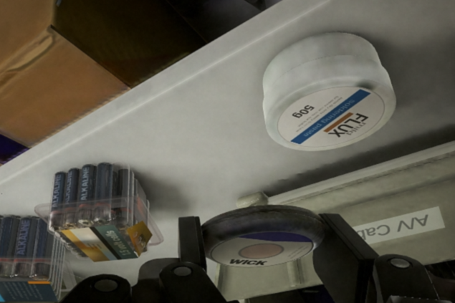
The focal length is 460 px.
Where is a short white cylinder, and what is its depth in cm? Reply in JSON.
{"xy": [347, 94], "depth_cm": 20.1}
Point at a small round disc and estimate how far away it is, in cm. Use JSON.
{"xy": [284, 241], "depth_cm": 14.6}
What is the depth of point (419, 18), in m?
0.202
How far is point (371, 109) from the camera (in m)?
0.210
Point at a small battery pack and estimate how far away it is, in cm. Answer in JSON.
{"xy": [80, 215], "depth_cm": 28.4}
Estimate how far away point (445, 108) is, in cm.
25.9
